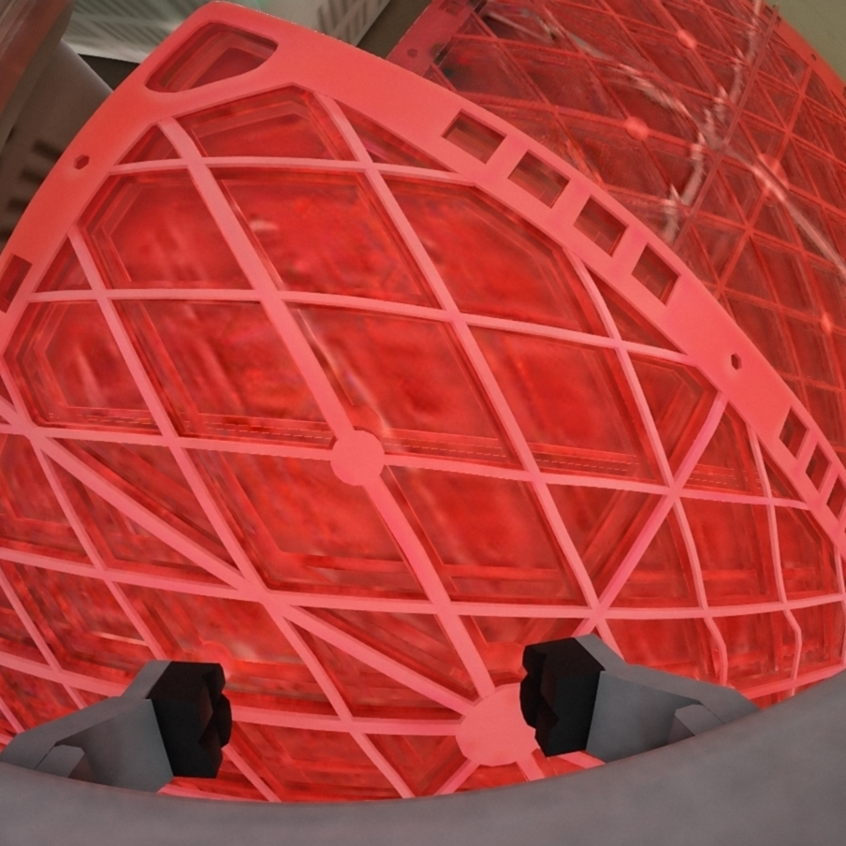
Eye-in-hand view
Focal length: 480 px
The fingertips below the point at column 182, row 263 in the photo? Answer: Yes
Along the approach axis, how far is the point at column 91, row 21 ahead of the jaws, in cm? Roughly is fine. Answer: 14 cm
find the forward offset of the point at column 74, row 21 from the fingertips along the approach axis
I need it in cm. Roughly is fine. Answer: 15 cm
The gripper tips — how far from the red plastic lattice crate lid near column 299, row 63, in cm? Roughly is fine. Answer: 16 cm
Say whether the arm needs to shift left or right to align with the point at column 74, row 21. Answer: Left
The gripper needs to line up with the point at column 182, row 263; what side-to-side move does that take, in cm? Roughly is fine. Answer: 6 cm left
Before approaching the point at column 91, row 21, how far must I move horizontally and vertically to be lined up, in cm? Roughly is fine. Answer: 18 cm left, then 34 cm up
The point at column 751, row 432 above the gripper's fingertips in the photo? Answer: Yes
